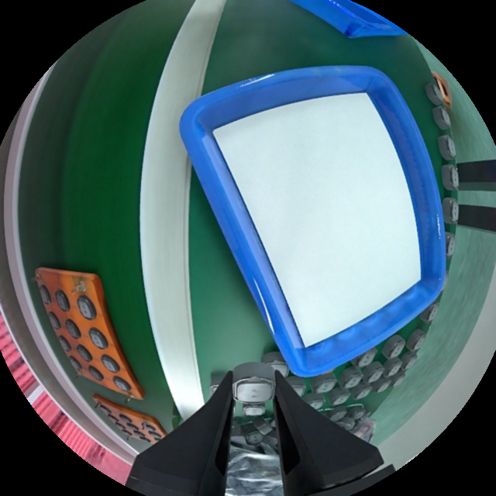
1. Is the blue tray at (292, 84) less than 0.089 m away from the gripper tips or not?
No
